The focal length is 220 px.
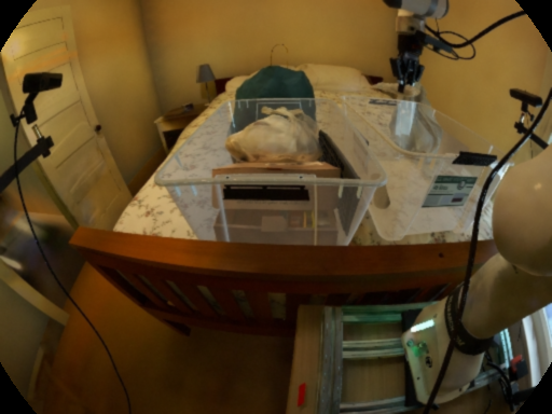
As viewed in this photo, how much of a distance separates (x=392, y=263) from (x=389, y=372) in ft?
0.774

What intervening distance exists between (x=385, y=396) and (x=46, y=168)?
6.457ft

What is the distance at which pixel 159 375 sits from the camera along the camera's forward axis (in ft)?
2.731

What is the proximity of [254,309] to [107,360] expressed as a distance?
1.243m

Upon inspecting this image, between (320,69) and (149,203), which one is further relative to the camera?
(320,69)

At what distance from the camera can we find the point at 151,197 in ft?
2.315

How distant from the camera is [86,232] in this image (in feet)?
1.448

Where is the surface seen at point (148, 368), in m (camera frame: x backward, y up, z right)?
(-0.855, -0.923, -0.732)

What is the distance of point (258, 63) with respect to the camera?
77.53 inches

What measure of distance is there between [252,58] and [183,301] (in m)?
2.298

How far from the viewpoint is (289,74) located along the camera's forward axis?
2.333 feet

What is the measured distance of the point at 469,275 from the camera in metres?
0.185

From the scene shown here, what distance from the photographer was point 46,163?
866 mm

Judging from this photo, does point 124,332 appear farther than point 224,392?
Yes

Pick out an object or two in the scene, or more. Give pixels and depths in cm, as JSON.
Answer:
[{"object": "pillow", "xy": [327, 78], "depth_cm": 159.7}, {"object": "white plastic bag", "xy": [299, 138], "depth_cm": 60.9}, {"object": "translucent cylinder", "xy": [408, 91], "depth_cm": 47.3}]

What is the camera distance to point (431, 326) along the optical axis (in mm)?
268

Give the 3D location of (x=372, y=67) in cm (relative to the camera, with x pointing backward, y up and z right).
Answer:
(-186.4, 151.2, 104.5)

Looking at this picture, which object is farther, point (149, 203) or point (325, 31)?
point (325, 31)
